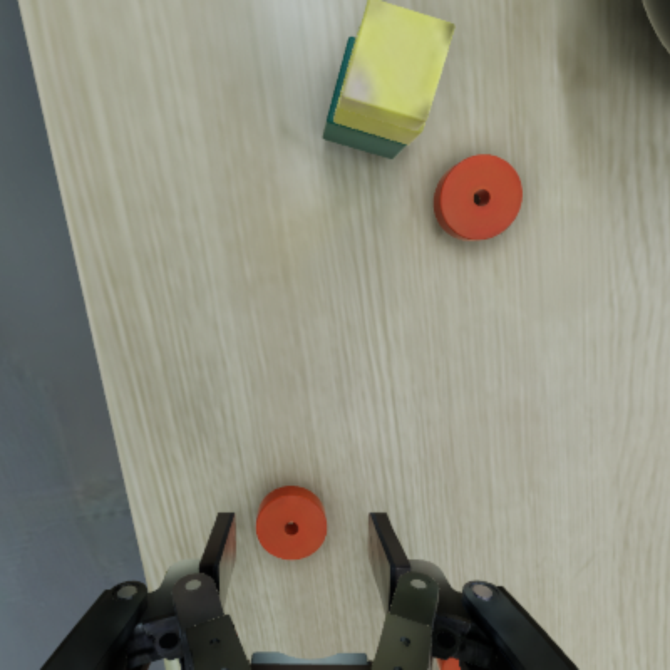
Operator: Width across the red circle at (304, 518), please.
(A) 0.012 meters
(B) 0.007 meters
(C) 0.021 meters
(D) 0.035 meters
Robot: (D)
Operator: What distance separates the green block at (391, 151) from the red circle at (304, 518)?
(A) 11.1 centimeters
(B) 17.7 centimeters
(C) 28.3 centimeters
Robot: (B)
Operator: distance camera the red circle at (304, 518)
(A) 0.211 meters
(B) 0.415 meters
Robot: (A)
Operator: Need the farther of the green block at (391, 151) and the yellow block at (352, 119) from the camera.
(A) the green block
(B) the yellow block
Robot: (A)
